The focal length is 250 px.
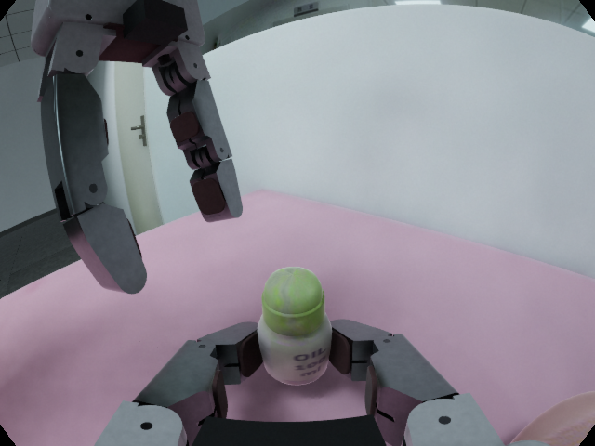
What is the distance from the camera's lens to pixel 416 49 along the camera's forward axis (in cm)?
38.6

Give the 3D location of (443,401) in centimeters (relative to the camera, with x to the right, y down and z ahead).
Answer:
(5.8, 7.1, 6.7)

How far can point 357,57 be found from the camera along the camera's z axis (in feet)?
1.531

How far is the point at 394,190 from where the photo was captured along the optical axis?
1.752 feet

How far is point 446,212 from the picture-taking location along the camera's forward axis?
47.3 cm

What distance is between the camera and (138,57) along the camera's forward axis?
0.142 meters

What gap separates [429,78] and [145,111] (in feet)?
4.889

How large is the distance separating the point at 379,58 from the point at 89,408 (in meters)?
0.735

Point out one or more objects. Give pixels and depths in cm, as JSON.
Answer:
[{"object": "white bottle", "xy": [277, 357], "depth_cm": 15.3}]

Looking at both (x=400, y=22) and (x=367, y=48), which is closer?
(x=400, y=22)

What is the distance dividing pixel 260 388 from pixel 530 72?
65.5 centimetres

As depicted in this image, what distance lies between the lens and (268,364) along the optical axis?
0.166 metres

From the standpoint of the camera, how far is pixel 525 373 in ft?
0.510

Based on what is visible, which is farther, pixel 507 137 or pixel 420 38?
pixel 420 38

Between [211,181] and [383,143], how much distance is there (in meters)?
0.438

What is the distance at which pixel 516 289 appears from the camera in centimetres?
28.8

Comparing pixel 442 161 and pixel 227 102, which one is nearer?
pixel 442 161

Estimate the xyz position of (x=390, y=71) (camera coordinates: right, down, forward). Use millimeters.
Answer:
(200, -328, 439)
